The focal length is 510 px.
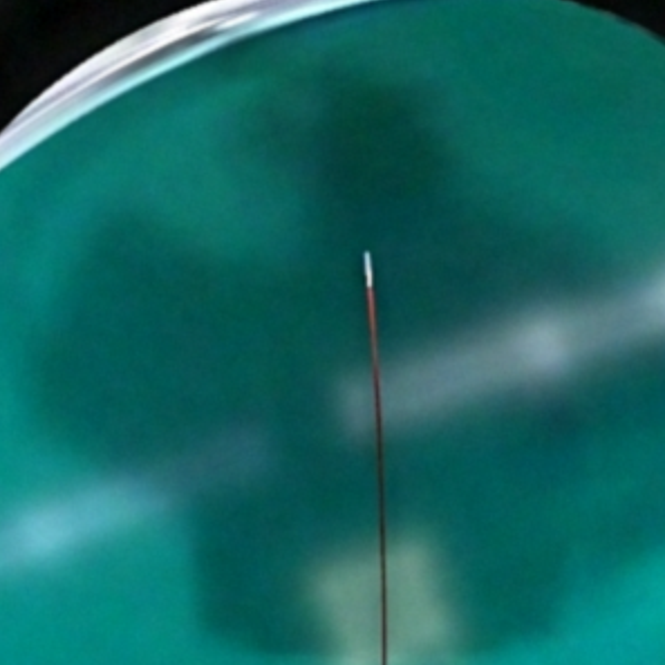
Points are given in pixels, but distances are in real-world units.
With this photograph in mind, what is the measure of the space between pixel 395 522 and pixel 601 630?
7.4 cm

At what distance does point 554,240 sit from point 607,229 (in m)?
0.019

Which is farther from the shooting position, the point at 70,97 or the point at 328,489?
the point at 70,97

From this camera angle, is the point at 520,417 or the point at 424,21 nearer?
the point at 520,417

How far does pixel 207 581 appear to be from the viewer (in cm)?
13.1

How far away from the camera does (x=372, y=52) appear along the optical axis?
152 millimetres

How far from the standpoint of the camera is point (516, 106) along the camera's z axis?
14.6 centimetres

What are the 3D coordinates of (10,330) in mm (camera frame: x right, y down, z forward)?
(-107, -7, 149)

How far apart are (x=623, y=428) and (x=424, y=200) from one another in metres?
0.086

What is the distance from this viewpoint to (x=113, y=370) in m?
0.143

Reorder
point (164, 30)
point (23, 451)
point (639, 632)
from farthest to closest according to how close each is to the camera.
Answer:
1. point (164, 30)
2. point (23, 451)
3. point (639, 632)

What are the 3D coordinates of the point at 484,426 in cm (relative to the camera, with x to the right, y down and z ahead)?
(4.1, 2.4, 13.2)

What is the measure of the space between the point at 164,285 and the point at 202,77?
0.074m

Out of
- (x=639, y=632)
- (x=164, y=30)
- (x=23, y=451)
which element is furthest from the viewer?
(x=164, y=30)

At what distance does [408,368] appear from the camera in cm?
13.6

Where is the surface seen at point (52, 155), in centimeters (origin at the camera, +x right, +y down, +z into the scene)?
(-9.7, -6.8, 15.8)

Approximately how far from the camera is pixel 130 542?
13.5cm

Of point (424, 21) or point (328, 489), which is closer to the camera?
point (328, 489)

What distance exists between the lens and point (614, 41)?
14.8 cm

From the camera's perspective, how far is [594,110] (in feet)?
0.473

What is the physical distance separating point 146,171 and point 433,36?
0.332ft

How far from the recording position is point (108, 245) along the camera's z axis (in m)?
0.150

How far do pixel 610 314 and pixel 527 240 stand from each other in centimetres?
3.2
